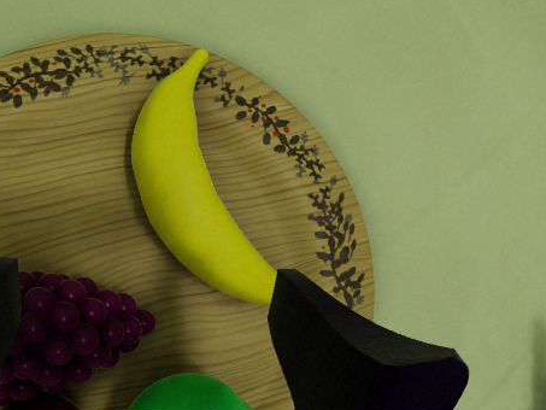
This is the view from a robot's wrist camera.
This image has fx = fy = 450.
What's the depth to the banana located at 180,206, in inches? 8.3
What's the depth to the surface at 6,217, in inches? 8.5
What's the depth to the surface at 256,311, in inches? 10.2
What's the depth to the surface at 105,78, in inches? 9.3
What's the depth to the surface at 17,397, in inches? 6.6
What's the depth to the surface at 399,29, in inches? 13.4
